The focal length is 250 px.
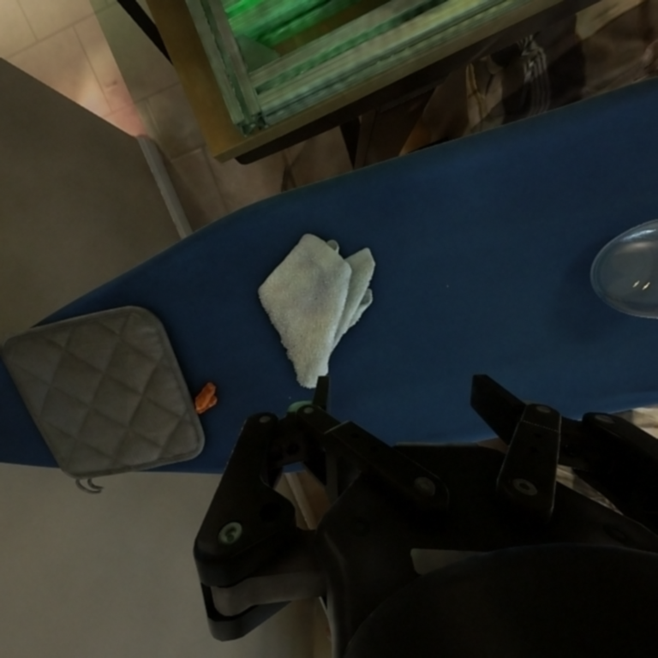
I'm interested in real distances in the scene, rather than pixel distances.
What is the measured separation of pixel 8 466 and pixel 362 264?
640 millimetres

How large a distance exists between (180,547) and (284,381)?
688 millimetres

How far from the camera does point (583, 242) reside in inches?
10.49

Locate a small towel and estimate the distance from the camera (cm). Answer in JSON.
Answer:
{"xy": [302, 285], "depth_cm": 26.5}

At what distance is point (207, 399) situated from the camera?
12.19 inches

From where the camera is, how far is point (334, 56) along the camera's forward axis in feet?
0.95

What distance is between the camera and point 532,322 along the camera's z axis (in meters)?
0.29

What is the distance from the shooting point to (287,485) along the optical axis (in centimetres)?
134.3

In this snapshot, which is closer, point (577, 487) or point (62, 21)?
point (577, 487)

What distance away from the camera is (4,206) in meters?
0.51

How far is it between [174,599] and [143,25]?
3.475 feet

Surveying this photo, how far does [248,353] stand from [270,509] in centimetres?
25.2

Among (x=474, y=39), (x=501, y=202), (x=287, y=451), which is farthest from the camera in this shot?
(x=474, y=39)

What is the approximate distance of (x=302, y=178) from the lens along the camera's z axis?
1.07m

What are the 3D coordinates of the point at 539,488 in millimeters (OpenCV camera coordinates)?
(54, 41, 65)

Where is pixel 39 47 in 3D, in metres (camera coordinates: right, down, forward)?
(-1.120, -1.090, 0.983)

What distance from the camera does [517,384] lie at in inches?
11.93

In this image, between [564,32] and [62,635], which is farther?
[564,32]
